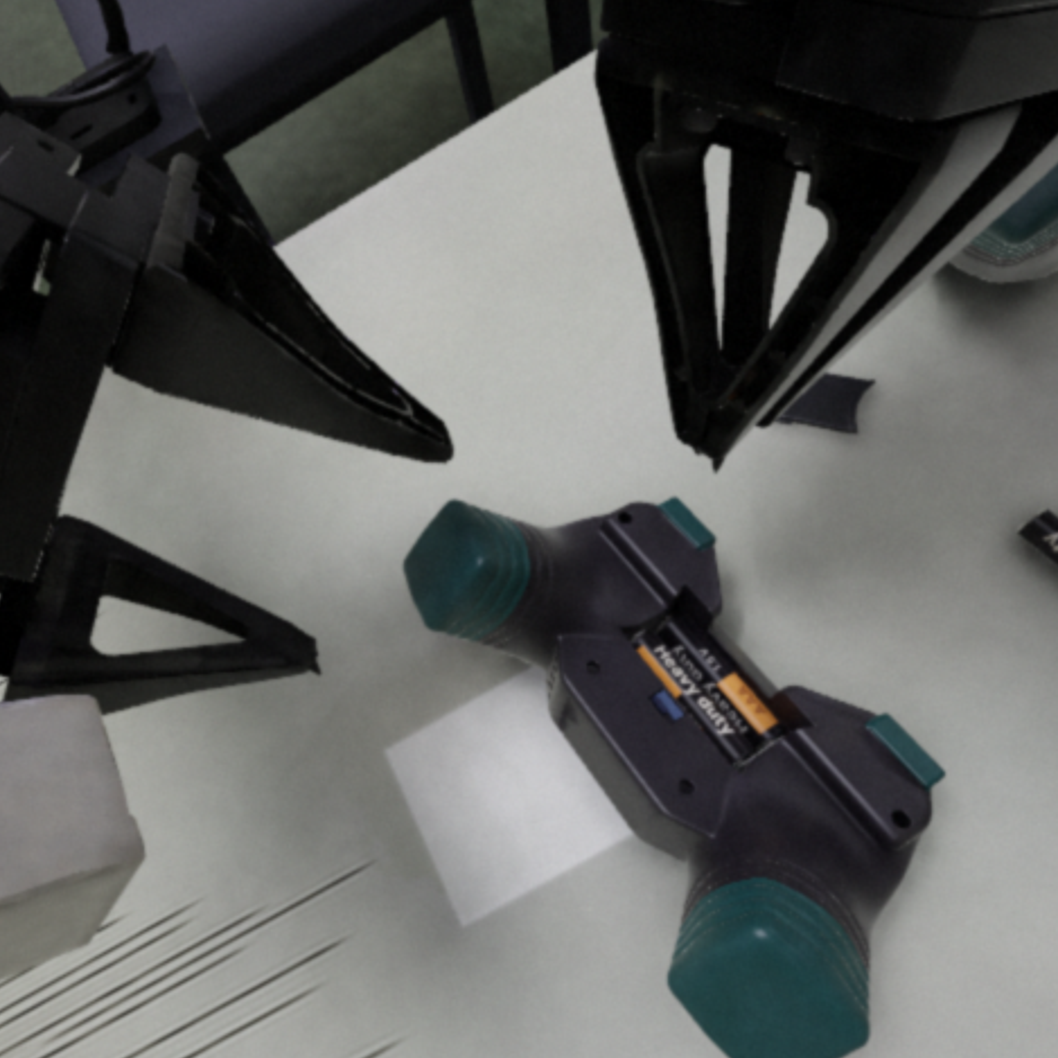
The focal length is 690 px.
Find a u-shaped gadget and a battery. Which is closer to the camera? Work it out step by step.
U-shaped gadget: at (797, 998), depth ~ 13.5 cm
Battery: at (700, 713), depth ~ 19.1 cm
Compare the depths: 13.5 < 19.1
Closer: u-shaped gadget
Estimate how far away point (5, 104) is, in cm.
37.6
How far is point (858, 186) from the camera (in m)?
0.105
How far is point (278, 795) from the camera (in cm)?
24.9
